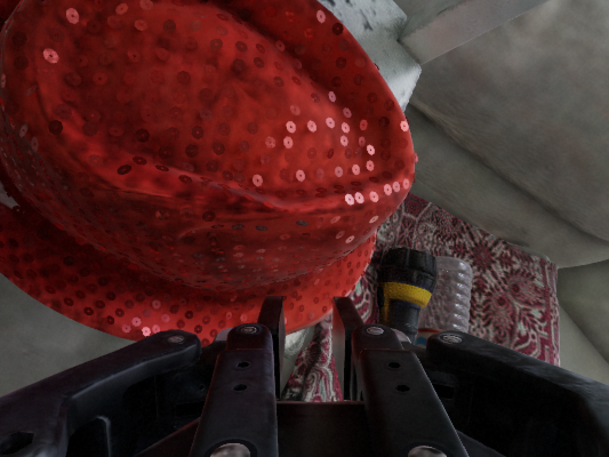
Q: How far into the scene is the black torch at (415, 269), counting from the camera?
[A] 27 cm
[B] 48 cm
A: B
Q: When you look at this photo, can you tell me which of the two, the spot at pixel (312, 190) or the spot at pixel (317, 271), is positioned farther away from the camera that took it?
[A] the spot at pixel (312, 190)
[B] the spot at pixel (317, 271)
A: B
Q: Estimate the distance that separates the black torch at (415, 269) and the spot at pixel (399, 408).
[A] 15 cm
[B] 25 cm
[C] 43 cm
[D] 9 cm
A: C
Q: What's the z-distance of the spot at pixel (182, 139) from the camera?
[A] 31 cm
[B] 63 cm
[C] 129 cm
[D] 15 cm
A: D
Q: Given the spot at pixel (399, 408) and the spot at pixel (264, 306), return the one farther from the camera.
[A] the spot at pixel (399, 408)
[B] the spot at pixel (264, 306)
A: B
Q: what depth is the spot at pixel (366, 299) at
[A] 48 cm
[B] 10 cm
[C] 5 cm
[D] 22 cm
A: A
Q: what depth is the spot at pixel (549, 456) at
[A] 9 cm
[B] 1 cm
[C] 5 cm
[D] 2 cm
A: A
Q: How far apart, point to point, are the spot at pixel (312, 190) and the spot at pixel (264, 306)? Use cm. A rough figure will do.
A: 6 cm
